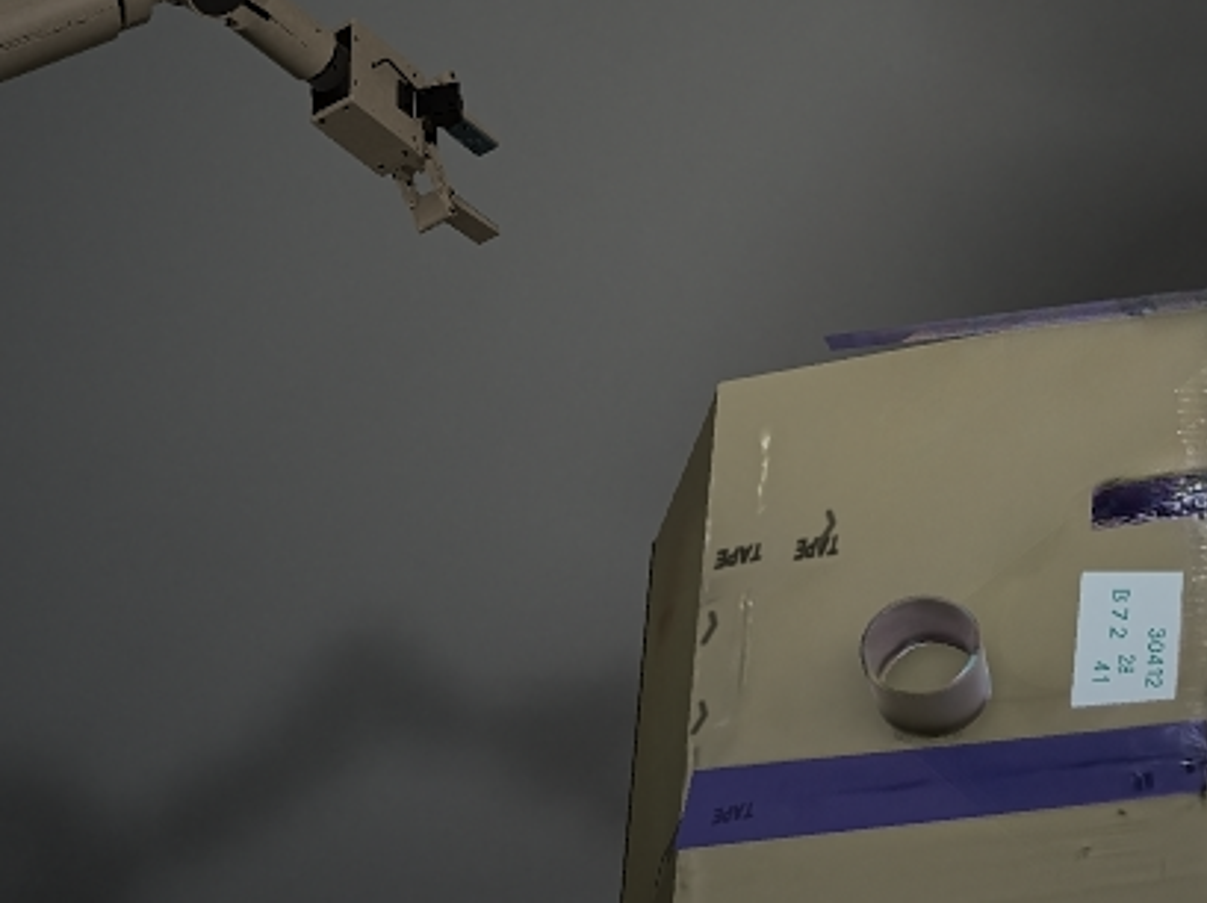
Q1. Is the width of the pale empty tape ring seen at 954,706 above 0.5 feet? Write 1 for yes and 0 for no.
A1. 0

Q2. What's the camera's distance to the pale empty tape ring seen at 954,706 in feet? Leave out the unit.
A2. 13.8

